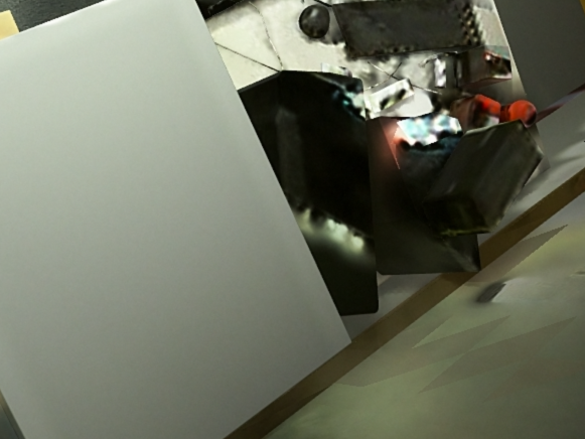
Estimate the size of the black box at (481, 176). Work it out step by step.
Actual size ≈ 28.6 cm
Edges: (442, 236), (520, 119)
Size in the image = √((520 - 442)² + (236 - 119)²) = 141 px
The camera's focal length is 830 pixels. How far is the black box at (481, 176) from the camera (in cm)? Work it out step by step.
Depth = focal length · actual size / size in the image = 830 · 28.6 / 141 = 168.4 cm
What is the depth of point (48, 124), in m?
0.83
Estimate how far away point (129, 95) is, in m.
0.88
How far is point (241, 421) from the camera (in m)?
0.90
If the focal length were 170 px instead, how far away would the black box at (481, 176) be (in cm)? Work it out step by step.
Depth = focal length · actual size / size in the image = 170 · 28.6 / 141 = 34.5 cm
